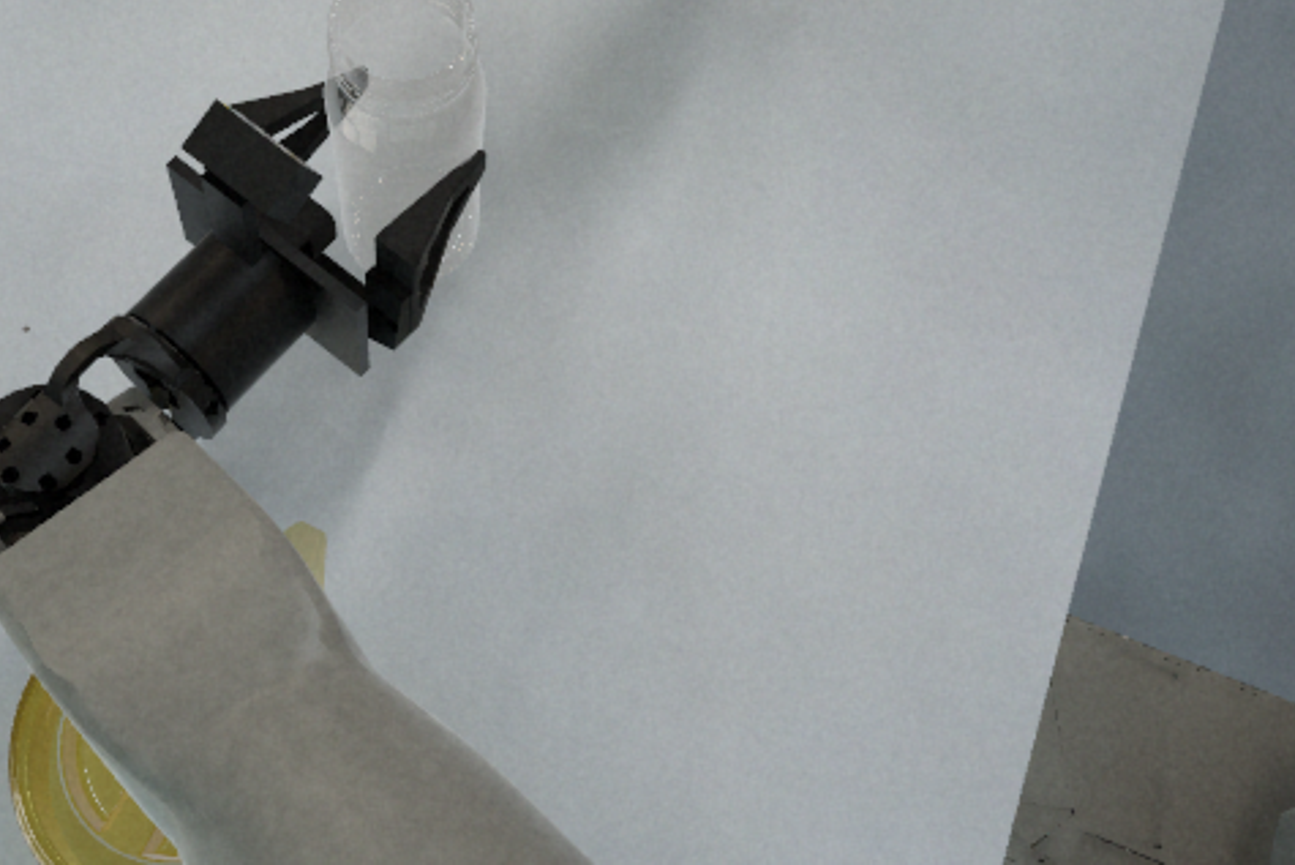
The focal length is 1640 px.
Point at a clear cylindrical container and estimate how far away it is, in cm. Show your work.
Location: (432, 118)
Opposite edges: (327, 115), (485, 115)
Size in the image = 485 - 327 = 158 px
Physical size ≈ 6.4 cm
Depth = focal length × physical size / size in the image = 1640 × 6.4 / 158 = 66.4 cm
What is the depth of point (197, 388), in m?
0.64
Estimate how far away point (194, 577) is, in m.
0.54
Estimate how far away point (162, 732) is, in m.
0.51
